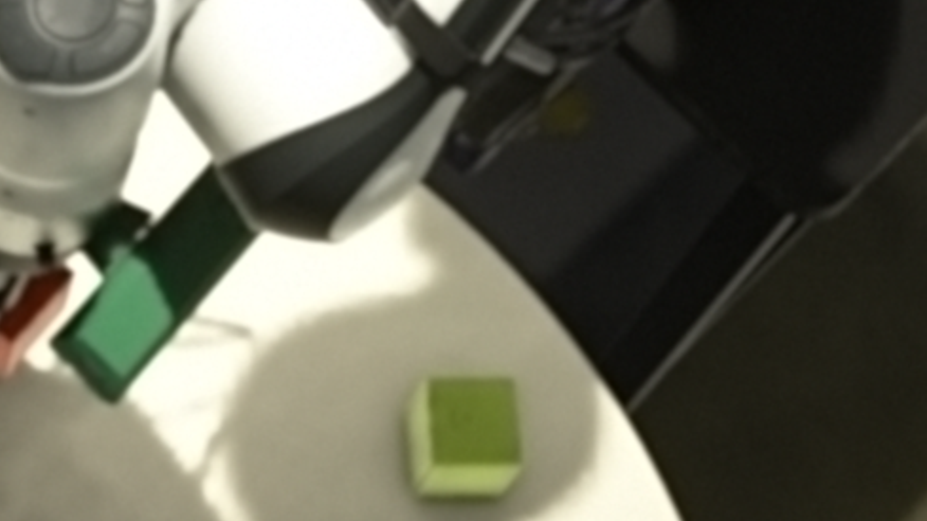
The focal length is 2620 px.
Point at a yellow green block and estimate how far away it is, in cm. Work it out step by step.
Pixel: (484, 457)
Edge pixels: (464, 377), (464, 494)
Span in the image = 494 - 377 = 117 px
True span ≈ 7.0 cm
Distance = focal length * true span / span in the image = 2620 * 7.0 / 117 = 156.8 cm
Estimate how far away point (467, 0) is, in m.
1.102
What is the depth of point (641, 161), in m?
2.190
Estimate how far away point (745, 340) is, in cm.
241.5
